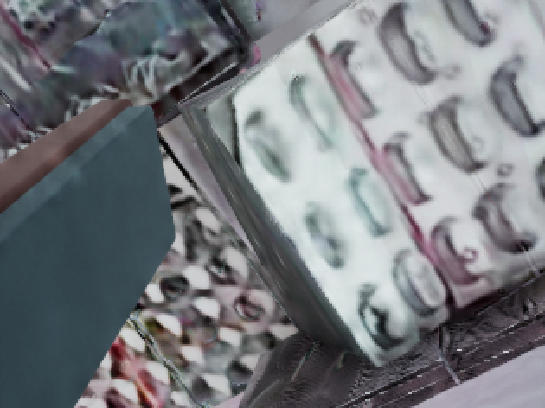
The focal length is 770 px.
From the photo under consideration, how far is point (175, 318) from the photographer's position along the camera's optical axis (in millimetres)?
254

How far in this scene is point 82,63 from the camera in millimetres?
220

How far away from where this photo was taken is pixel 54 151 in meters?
0.085

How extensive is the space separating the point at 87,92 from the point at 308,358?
0.098 meters

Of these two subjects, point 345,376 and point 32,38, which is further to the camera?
point 32,38

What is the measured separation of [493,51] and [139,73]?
10.0cm

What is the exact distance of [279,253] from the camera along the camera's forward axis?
207 millimetres

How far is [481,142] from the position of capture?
0.169 metres

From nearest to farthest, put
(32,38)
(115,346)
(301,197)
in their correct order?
(301,197)
(32,38)
(115,346)

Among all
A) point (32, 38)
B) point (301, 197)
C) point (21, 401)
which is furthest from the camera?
point (32, 38)

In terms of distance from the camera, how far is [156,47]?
0.213 metres

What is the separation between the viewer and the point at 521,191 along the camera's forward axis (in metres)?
0.172

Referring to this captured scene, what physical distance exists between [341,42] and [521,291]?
2.87 inches

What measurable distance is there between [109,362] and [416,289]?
0.411 feet

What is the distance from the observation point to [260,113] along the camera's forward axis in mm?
177

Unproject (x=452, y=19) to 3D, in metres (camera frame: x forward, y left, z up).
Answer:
(0.162, -0.038, 0.039)

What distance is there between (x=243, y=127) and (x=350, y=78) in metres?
0.027

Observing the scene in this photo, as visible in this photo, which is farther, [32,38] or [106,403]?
[106,403]

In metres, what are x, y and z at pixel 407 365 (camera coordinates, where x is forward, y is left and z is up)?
(0.186, -0.033, -0.040)

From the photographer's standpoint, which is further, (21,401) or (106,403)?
(106,403)

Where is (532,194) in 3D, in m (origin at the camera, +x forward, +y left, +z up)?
(0.172, -0.060, 0.002)

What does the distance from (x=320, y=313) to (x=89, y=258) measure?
0.134 meters

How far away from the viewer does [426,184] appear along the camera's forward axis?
176 millimetres
